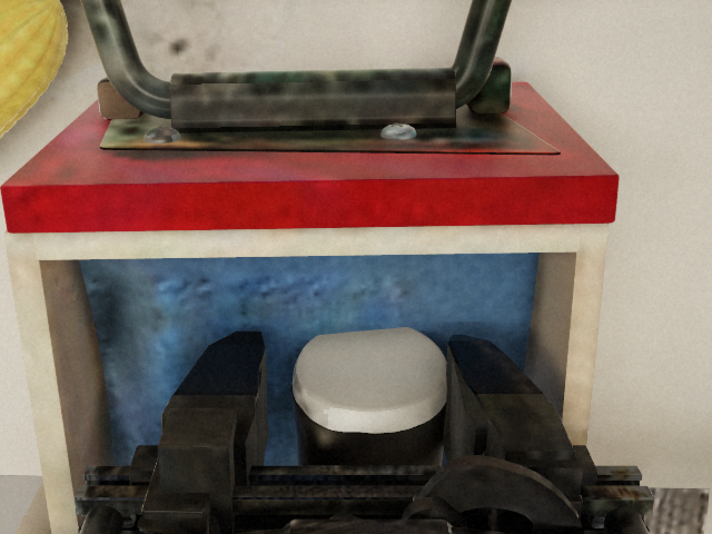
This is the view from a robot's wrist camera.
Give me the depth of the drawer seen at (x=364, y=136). 0.197 metres
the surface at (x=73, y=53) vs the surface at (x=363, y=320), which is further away The surface at (x=73, y=53)
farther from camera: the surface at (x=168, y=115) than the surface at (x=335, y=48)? Nope
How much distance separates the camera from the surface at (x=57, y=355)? 0.185 metres
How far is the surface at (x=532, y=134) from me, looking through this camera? 0.196 metres
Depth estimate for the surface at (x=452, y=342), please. 0.197 metres
